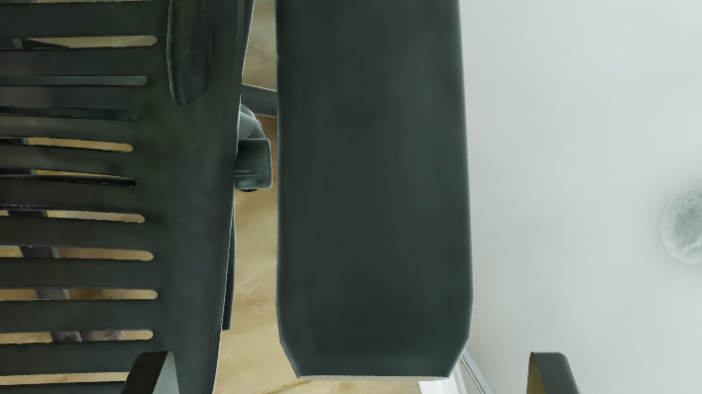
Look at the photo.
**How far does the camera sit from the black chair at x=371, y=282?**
20.8 cm

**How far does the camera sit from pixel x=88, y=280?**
53.3 cm

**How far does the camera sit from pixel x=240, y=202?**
100.8 cm

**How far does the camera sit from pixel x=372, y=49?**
22.1 cm

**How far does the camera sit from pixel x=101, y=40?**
95.8 cm

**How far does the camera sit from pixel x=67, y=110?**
61.6 cm

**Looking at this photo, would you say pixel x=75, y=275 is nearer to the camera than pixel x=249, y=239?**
yes

